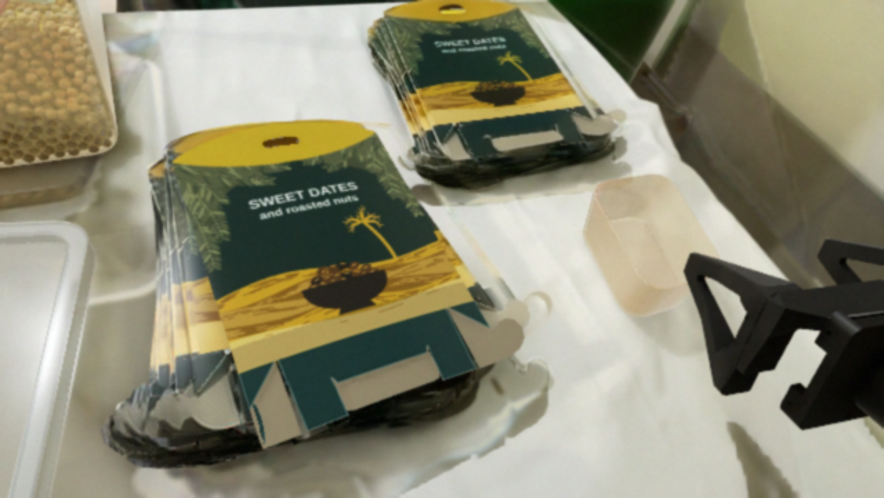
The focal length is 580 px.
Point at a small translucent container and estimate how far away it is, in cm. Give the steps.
Position in the image: (633, 244)
Edge pixels: (616, 179), (680, 304)
Span in the image = sqrt((680 - 616)^2 + (304 - 179)^2) = 140 px
Physical span: about 11.0 cm
Distance from the camera = focal length * physical span / span in the image = 580 * 11.0 / 140 = 45.6 cm
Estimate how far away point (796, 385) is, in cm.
28.4
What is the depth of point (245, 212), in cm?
37.5
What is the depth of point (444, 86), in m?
0.531
